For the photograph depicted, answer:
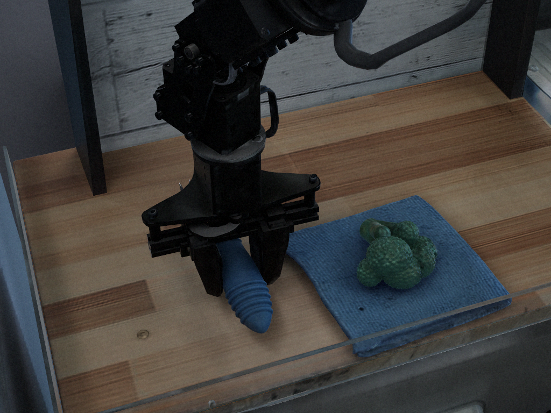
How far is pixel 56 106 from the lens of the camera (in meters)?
1.65

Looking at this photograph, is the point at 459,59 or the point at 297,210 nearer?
the point at 297,210

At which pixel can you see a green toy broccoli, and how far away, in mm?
(395, 263), 538 mm

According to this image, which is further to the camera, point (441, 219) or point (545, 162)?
point (545, 162)

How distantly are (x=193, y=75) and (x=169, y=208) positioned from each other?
0.10 meters

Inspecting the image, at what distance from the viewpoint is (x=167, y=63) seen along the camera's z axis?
456mm

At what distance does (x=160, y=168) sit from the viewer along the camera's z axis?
2.178ft

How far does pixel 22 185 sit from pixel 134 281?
5.33 inches

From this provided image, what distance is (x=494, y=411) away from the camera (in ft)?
2.15

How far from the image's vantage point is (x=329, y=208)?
626 millimetres

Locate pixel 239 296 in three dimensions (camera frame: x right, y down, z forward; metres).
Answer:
(-0.020, 0.051, 0.516)

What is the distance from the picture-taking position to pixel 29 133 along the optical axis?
158.5 centimetres

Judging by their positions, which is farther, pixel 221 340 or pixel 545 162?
pixel 545 162

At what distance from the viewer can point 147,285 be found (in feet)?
1.88

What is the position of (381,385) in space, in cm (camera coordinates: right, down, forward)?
(6.9, 11.6, 58.6)

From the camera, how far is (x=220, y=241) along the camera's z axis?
0.51 m

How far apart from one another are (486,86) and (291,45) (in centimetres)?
17.2

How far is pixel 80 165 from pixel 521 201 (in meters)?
0.32
